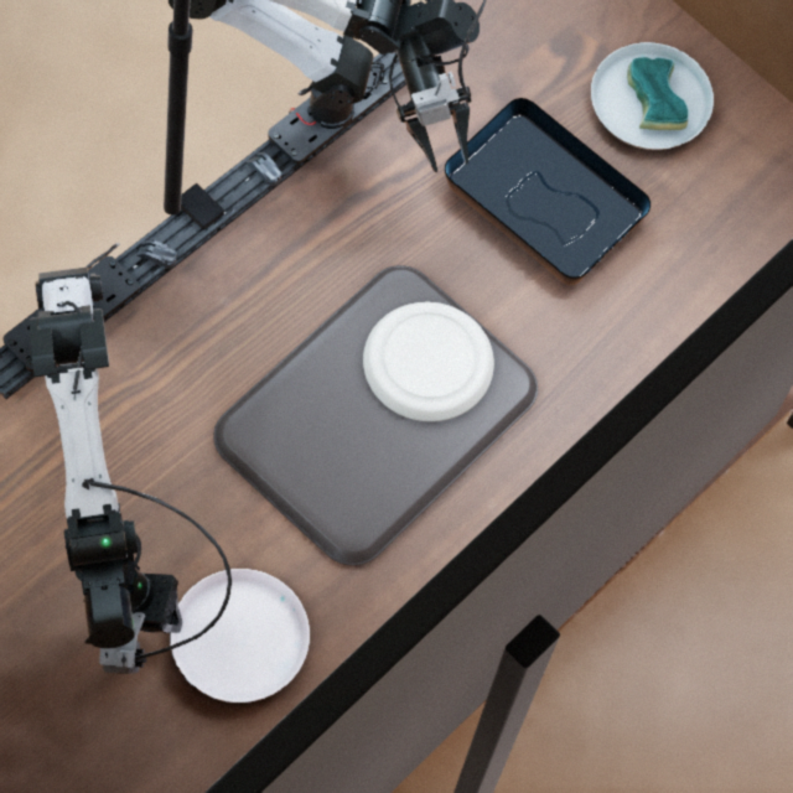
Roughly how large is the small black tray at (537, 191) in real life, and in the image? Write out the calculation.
Real size: about 26.4 cm
Edges: (478, 132), (614, 246)
Size in pixels = sqrt((614 - 478)^2 + (246 - 132)^2) = 177 px
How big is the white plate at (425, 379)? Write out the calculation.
Real size: about 18.5 cm
Edges: (363, 361), (494, 361)
Size in pixels = 494 - 363 = 131 px
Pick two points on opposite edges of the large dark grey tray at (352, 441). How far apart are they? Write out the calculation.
Real size: about 29.6 cm
Edges: (305, 339), (448, 487)
Size in pixels = sqrt((448 - 305)^2 + (487 - 339)^2) = 206 px
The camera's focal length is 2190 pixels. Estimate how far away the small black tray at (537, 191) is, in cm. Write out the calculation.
Distance = focal length * real size / size in pixels = 2190 * 26.4 / 177 = 326.6 cm
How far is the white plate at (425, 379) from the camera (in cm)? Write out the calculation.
Distance = focal length * real size / size in pixels = 2190 * 18.5 / 131 = 309.3 cm
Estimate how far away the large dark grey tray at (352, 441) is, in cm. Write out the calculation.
Distance = focal length * real size / size in pixels = 2190 * 29.6 / 206 = 314.7 cm
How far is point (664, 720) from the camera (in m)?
3.721
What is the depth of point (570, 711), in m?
3.717
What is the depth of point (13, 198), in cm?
404.6
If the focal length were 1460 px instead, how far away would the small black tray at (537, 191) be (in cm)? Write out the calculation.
Distance = focal length * real size / size in pixels = 1460 * 26.4 / 177 = 217.8 cm
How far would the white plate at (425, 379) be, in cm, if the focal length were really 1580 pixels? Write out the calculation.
Distance = focal length * real size / size in pixels = 1580 * 18.5 / 131 = 223.1 cm
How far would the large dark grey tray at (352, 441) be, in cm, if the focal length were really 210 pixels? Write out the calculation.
Distance = focal length * real size / size in pixels = 210 * 29.6 / 206 = 30.2 cm
